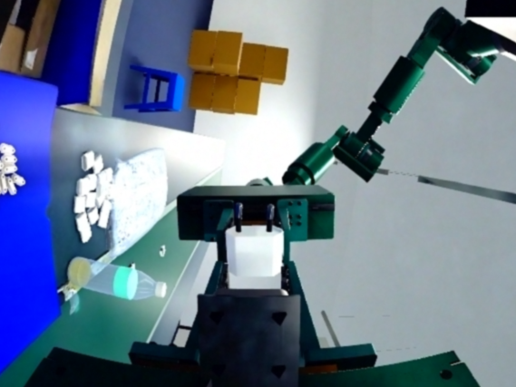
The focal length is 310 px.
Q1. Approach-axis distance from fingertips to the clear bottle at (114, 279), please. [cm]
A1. about 28.5cm

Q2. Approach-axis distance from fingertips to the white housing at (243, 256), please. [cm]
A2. about 1.2cm

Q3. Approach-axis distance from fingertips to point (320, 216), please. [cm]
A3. about 11.0cm

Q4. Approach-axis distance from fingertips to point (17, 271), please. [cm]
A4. about 14.1cm

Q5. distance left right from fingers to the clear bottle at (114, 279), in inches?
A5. 10.6in to the left

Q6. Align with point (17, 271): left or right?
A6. left

